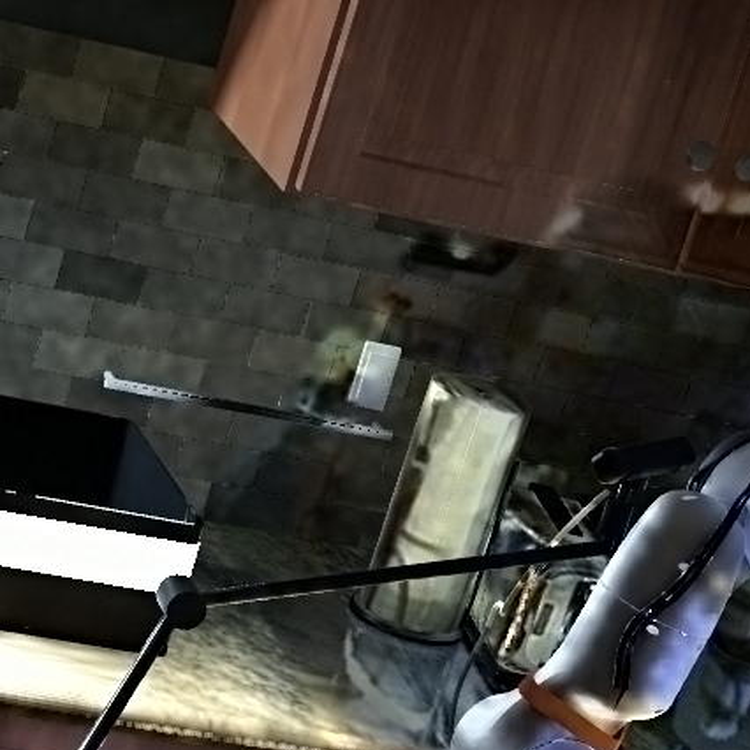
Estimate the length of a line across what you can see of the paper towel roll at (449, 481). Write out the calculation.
Actual size ≈ 11.8 cm
Endpoints: (402, 466), (501, 499)
Size in pixels = √((501 - 402)² + (499 - 466)²) = 104 px
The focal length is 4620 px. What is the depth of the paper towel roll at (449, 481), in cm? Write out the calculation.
Depth = focal length · actual size / size in pixels = 4620 · 11.8 / 104 = 524.2 cm
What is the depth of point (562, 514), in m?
5.255
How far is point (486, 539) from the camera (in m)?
5.255
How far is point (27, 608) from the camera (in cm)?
486.8
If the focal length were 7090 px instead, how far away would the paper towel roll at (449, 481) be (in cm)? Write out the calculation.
Depth = focal length · actual size / size in pixels = 7090 · 11.8 / 104 = 804.4 cm
